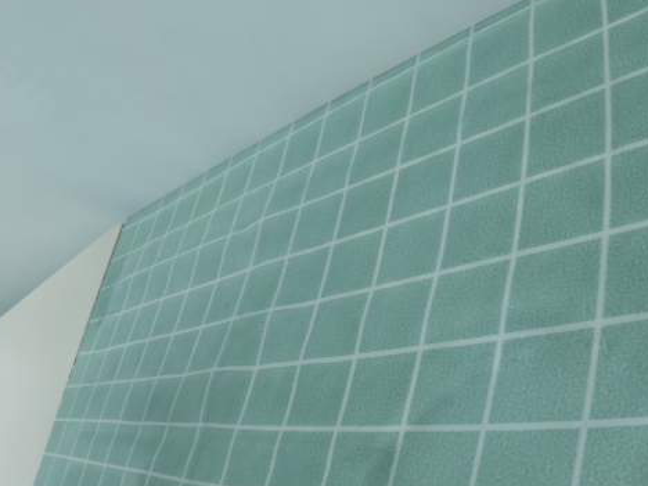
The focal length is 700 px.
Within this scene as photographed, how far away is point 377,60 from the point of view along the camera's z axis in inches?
18.37

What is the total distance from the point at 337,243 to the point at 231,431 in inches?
5.19

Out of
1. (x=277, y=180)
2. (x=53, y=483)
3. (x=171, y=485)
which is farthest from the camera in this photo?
(x=53, y=483)

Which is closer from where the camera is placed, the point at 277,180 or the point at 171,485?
the point at 171,485

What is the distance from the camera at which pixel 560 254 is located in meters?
0.285

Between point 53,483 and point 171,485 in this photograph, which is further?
point 53,483

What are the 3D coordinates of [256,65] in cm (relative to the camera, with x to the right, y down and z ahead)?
(-4.7, -13.0, 50.3)

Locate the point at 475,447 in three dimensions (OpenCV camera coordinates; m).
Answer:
(0.062, 0.081, 0.271)

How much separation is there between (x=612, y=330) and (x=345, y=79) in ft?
0.991

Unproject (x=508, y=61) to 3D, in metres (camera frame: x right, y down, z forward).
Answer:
(0.103, -0.099, 0.371)

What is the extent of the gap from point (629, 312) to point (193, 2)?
0.345m

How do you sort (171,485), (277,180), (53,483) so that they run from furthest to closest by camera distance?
(53,483) > (277,180) > (171,485)

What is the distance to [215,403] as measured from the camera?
17.48 inches

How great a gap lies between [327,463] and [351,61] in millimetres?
272

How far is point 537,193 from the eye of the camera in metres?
0.311

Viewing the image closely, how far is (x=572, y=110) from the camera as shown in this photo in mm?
316

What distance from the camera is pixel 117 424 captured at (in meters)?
0.557

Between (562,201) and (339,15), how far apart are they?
210 millimetres

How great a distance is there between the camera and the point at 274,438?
37.9 cm

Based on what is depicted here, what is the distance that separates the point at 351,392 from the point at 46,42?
15.04 inches

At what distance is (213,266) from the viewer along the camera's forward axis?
550mm

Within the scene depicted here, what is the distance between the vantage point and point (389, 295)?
0.362 meters
